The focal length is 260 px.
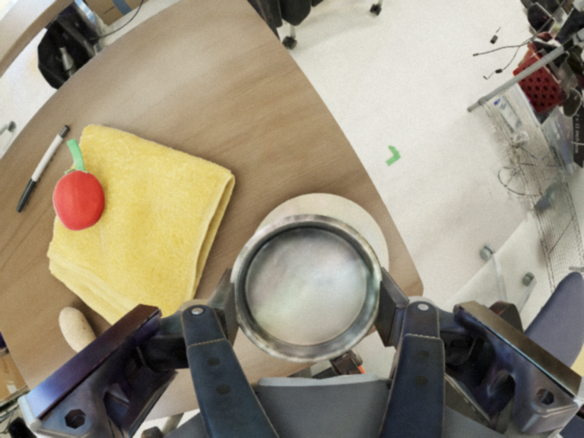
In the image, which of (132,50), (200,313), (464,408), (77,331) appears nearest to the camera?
(200,313)

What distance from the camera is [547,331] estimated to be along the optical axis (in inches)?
17.95

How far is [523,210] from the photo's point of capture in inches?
37.55

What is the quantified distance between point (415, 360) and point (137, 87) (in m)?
0.319

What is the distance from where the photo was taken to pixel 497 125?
0.966m

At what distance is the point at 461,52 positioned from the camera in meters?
0.979

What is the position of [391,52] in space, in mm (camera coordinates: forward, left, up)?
(966, -459, 769)

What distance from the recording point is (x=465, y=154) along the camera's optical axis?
955mm

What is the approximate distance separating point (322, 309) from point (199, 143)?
18.6cm

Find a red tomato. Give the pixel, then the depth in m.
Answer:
(79, 201), 0.156 m

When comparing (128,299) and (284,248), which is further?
(128,299)

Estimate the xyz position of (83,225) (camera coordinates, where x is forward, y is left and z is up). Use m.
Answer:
(0.168, 0.175, -0.005)

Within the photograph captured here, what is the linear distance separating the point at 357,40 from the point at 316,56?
0.230m

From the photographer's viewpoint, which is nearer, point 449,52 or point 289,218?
point 289,218

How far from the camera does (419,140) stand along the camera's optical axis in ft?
3.122

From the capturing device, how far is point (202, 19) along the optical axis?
0.227 metres

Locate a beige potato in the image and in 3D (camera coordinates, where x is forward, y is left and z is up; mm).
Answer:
(80, 330), at (190, 223, -117)

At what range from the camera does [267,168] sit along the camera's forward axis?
223 mm

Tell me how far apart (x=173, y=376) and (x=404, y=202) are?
99.6 cm
